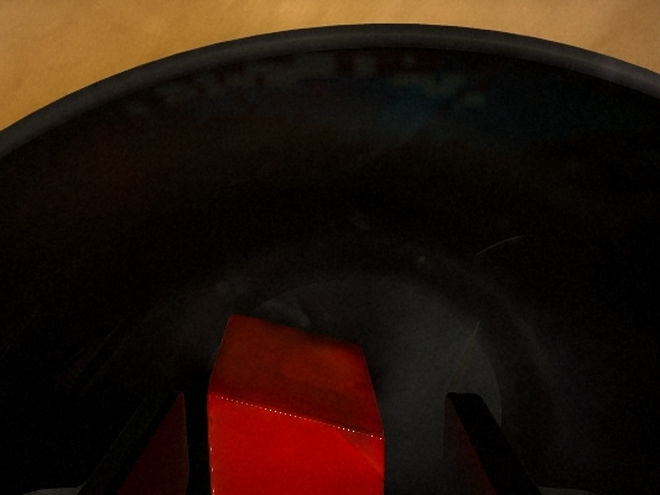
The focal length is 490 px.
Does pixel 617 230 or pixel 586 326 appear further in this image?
pixel 586 326

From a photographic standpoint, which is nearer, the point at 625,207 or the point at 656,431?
the point at 625,207

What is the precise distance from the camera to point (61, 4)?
111 millimetres

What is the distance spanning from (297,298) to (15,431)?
66 mm

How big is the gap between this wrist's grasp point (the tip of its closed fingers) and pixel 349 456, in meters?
0.024

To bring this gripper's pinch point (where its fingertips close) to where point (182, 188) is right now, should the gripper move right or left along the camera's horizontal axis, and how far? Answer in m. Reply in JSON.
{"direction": "left", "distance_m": 0.025}

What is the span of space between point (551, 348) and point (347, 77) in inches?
3.72

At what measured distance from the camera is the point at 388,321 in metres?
0.124

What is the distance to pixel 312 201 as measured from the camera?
0.110m

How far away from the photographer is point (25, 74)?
114mm

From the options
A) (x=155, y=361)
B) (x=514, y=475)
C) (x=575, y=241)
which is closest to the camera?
(x=514, y=475)

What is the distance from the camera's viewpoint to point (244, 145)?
0.084 m

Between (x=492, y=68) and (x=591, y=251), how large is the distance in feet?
0.201

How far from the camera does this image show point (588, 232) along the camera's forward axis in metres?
0.097

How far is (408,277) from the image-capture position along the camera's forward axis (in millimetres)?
122

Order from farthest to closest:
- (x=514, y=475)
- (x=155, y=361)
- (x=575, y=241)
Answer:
(x=155, y=361) → (x=575, y=241) → (x=514, y=475)

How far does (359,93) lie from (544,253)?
0.212 ft

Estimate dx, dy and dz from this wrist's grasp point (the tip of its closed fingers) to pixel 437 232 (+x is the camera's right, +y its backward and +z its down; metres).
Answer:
(0.029, -0.007, -0.043)

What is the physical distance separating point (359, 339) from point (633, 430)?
0.068 meters

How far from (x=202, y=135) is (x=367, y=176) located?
40mm

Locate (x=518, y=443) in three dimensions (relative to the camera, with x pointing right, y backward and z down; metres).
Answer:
(0.050, -0.132, 0.053)

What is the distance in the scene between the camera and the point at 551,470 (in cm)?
13.1

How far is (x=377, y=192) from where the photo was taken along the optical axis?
10.9 centimetres

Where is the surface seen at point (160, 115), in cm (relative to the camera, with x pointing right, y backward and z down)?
(-2.1, -6.1, -1.7)

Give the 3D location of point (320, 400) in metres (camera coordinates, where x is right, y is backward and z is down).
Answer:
(-0.002, -0.091, 0.029)

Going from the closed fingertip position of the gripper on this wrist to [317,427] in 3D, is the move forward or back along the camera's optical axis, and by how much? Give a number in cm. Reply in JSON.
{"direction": "back", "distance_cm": 2.4}

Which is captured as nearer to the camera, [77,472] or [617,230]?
[617,230]
